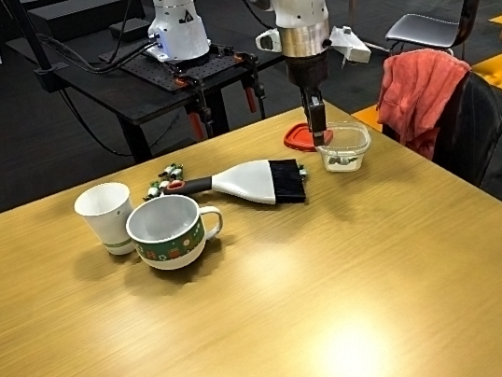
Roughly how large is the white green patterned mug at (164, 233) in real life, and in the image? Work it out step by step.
Real size ≈ 12.6 cm
Edge pixels: (141, 257), (196, 203)
Size in the image = sqrt((196 - 141)^2 + (257 - 203)^2) = 77 px
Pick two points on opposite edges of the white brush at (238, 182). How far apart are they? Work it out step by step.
Real size ≈ 27.7 cm
Edge pixels: (167, 185), (301, 181)
Size in the image = sqrt((301 - 167)^2 + (185 - 181)^2) = 134 px
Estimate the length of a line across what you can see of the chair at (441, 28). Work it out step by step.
Real size ≈ 47.2 cm
Edge pixels: (391, 27), (471, 30)
Size in the image = sqrt((471 - 391)^2 + (30 - 27)^2) = 80 px
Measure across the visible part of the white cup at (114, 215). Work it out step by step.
Real size ≈ 8.0 cm
Edge pixels: (94, 233), (131, 202)
Size in the image = sqrt((131 - 94)^2 + (233 - 202)^2) = 48 px
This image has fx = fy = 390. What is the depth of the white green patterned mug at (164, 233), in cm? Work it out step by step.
Depth = focal length * real size / size in the image = 390 * 12.6 / 77 = 63.8 cm
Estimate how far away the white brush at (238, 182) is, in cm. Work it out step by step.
Depth = focal length * real size / size in the image = 390 * 27.7 / 134 = 80.6 cm
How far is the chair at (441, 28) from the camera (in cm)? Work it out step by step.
Depth = focal length * real size / size in the image = 390 * 47.2 / 80 = 230.1 cm
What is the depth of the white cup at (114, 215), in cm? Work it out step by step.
Depth = focal length * real size / size in the image = 390 * 8.0 / 48 = 65.0 cm
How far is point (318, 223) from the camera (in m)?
0.739
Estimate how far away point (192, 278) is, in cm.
65.4
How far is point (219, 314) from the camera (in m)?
0.599
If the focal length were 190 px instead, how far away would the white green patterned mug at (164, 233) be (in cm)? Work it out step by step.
Depth = focal length * real size / size in the image = 190 * 12.6 / 77 = 31.1 cm
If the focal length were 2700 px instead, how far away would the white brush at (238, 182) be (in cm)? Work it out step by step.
Depth = focal length * real size / size in the image = 2700 * 27.7 / 134 = 558.1 cm
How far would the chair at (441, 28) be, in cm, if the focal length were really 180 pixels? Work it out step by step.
Depth = focal length * real size / size in the image = 180 * 47.2 / 80 = 106.2 cm
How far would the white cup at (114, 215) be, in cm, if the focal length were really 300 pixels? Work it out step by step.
Depth = focal length * real size / size in the image = 300 * 8.0 / 48 = 50.0 cm
